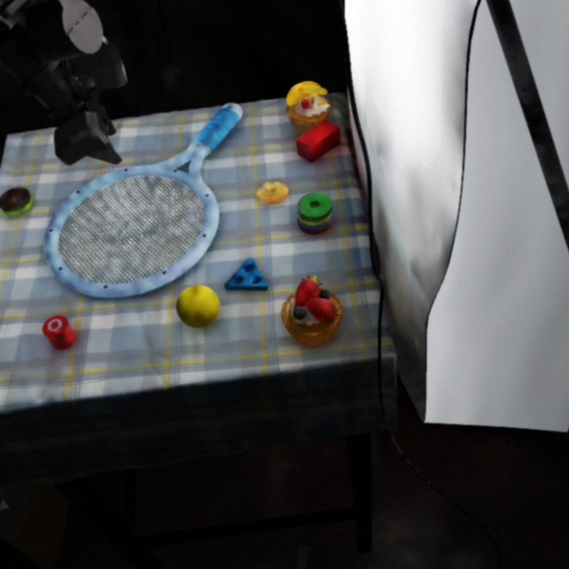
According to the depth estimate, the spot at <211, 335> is 777 millimetres from the camera.
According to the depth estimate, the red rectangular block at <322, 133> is 938 millimetres from the camera.
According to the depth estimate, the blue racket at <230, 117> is 994 millimetres from the camera.
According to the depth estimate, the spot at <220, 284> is 822 millimetres from the camera.
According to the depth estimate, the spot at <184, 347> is 770 millimetres from the camera.
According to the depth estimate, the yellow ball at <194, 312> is 752 millimetres from the camera.
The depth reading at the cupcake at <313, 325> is 720 millimetres.
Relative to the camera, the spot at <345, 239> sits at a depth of 848 millimetres.
